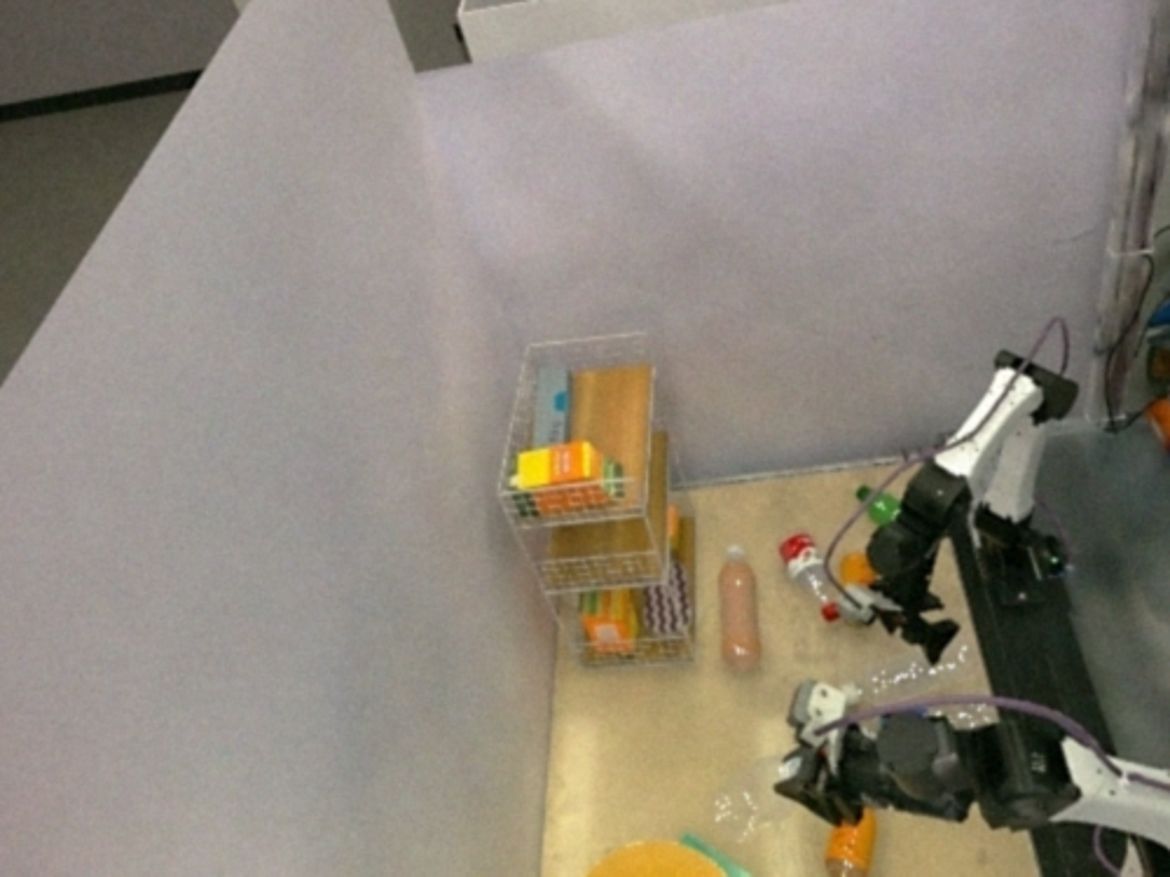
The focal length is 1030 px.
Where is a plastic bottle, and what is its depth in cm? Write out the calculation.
Position in the image: (742, 592)
Edges: (737, 552), (742, 671)
Size in the image = √((742 − 737)² + (671 − 552)²) = 119 px
Actual size ≈ 20.7 cm
Distance = focal length × actual size ÷ size in the image = 1030 × 20.7 ÷ 119 = 179.2 cm
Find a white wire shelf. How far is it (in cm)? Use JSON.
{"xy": [618, 536], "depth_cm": 163.1}
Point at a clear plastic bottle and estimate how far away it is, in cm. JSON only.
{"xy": [731, 800], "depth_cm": 115.4}
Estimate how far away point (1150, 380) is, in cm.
197.3
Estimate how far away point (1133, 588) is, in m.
1.669
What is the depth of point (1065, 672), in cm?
158.8
